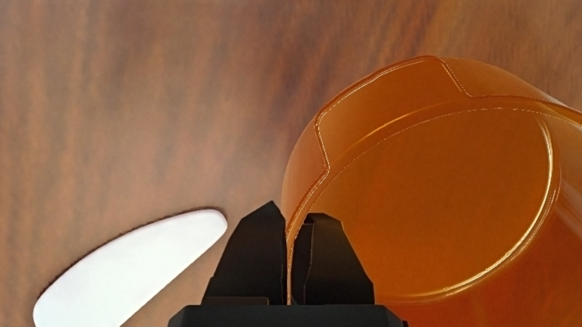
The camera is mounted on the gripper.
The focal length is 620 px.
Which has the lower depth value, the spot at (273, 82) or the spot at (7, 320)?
the spot at (273, 82)
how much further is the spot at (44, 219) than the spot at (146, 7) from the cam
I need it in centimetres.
approx. 2.8 centimetres
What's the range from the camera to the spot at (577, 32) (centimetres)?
approx. 17.8 centimetres
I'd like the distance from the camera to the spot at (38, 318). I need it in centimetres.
approx. 20.4 centimetres
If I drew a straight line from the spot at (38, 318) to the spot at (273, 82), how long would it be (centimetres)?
approx. 11.1 centimetres
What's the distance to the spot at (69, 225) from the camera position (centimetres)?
approx. 19.4 centimetres
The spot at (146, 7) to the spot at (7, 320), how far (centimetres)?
approx. 11.9 centimetres
